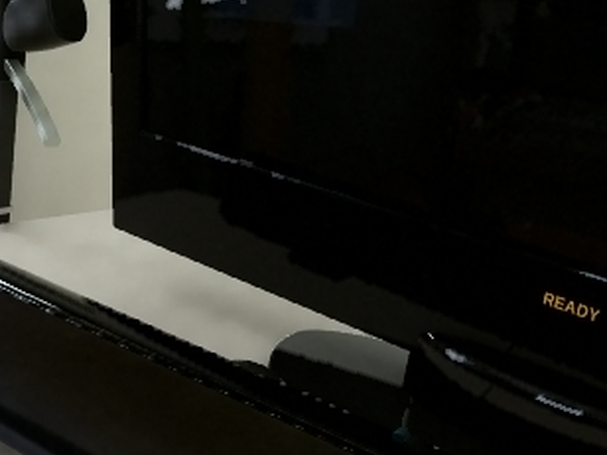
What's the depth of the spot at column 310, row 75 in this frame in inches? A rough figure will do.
approx. 18 in
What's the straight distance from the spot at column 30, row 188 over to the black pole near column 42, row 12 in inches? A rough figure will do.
approx. 25 in
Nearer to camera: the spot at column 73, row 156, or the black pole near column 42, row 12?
the black pole near column 42, row 12
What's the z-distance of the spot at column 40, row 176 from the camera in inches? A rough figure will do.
approx. 44 in
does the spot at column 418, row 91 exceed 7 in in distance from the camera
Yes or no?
yes
